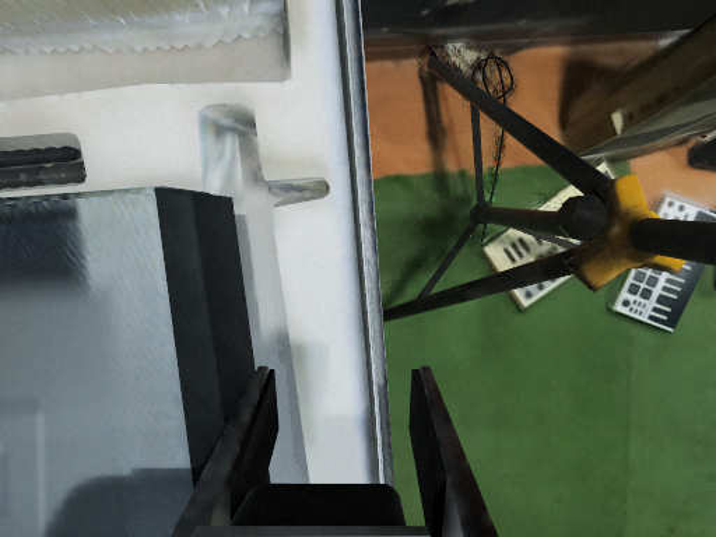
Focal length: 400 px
1. depth from camera for the black tripod stand near [631, 241]
42.4 cm
2. distance the spot at pixel [676, 125] and the thin black rod near [62, 155]
101.8 cm
3. How distant is the spot at pixel [227, 418] from the black tripod stand near [631, 241]?
44.6 cm
4. Check whether the distance from the camera to the spot at pixel [657, 325] exceeds 200 cm. Reply YES or NO.
NO
